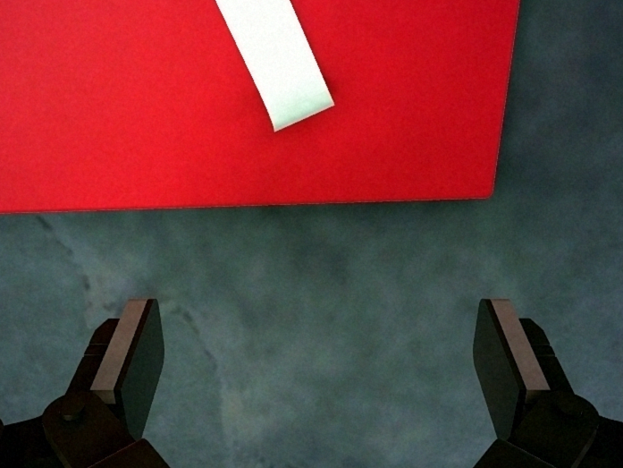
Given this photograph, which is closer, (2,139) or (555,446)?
(555,446)

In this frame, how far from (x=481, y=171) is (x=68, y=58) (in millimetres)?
126

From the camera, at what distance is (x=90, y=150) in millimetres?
191

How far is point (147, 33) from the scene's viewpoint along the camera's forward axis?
0.18 m

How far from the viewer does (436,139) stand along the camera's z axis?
20.3 centimetres

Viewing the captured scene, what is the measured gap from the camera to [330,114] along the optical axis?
0.643 ft

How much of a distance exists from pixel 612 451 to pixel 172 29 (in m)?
0.15

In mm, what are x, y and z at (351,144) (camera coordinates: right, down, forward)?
(12, -27, 201)

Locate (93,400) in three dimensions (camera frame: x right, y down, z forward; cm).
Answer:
(-4.5, 3.4, 13.8)

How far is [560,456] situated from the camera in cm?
12.5

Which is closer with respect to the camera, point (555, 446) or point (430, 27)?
point (555, 446)

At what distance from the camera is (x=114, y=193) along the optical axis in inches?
7.79

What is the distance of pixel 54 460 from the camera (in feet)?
0.43

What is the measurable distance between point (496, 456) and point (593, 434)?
2.5 cm

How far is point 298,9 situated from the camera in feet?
0.60

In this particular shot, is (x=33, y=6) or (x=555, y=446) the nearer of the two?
(x=555, y=446)
